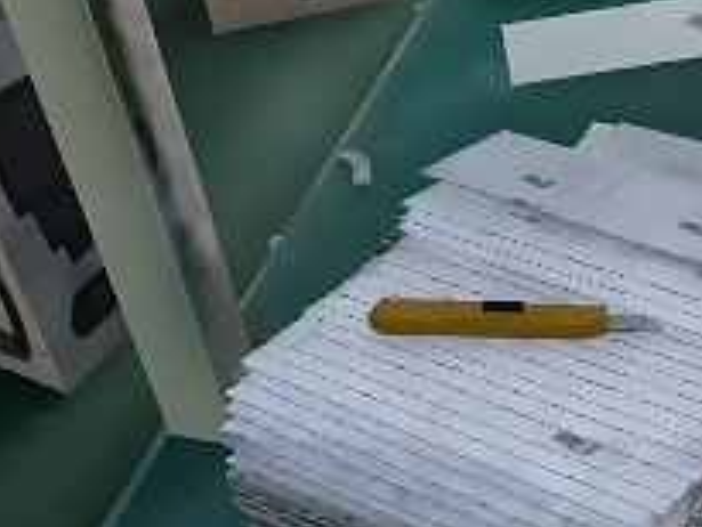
**Verify: the spot at x=491, y=159 has smaller depth from the camera than the spot at x=563, y=426.**
No.

**What is the Euclidean distance between the spot at x=624, y=285 and the spot at x=42, y=285, in millimetres?**
306 millimeters.

**I want to know how far the spot at x=354, y=350 is from the camera. Answer in millimetres.**
593 millimeters.

**What is the depth value of the spot at x=573, y=296, in millimetres?**
607 millimeters.

